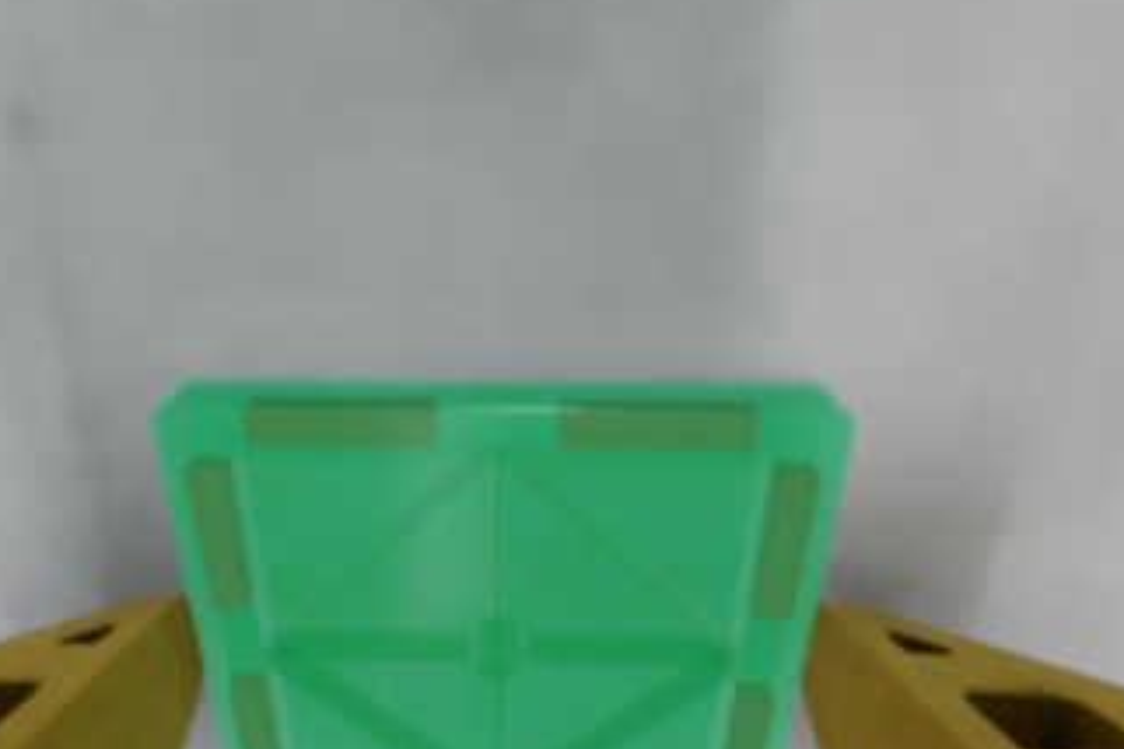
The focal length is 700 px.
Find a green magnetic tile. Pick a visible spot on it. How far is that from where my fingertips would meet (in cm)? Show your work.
Where the fingertips would meet: at (498, 624), depth ≈ 8.9 cm
Green magnetic tile: at (663, 589), depth ≈ 8.1 cm
Forward = object depth − fingertip depth = 8.1 − 8.9 = -0.8 cm
Right of the fingertips ≈ 1.9 cm
Down from the fingertips ≈ -0.8 cm
Distance = √(forward² + right² + down²) = √((-0.8)² + 1.9² + (-0.8)²) = 2.2 cm
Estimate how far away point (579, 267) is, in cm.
7.7
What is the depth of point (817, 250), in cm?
7.5
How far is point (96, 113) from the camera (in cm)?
7.2
